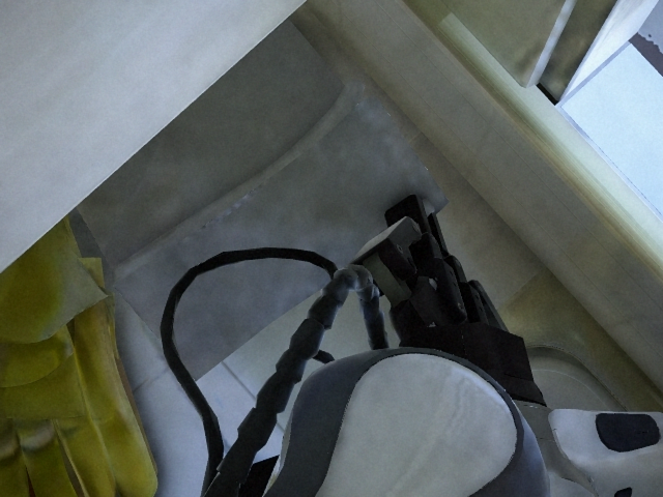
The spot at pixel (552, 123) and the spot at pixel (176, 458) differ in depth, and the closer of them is the spot at pixel (552, 123).
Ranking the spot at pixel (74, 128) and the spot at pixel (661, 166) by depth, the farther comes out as the spot at pixel (661, 166).
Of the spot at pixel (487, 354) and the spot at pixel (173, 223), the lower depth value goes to the spot at pixel (487, 354).
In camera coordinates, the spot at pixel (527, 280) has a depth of 981 mm.
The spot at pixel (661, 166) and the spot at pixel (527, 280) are 277 mm apart.
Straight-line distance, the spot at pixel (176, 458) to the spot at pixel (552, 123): 374 mm.
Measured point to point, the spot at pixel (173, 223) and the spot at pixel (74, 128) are 408 mm apart.
